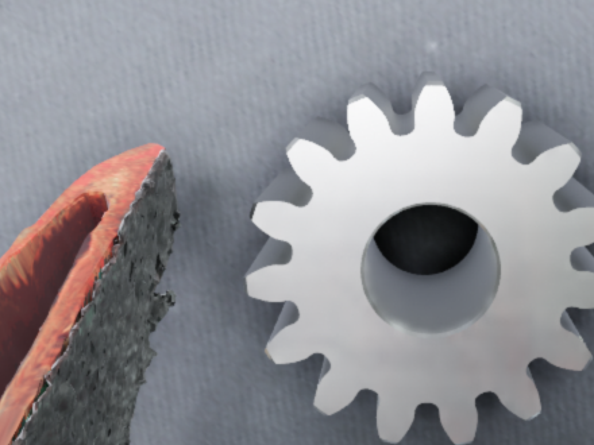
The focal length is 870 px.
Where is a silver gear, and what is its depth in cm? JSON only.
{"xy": [417, 335], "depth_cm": 9.9}
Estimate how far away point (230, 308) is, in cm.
12.5
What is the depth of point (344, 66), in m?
0.119
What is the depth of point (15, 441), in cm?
6.2
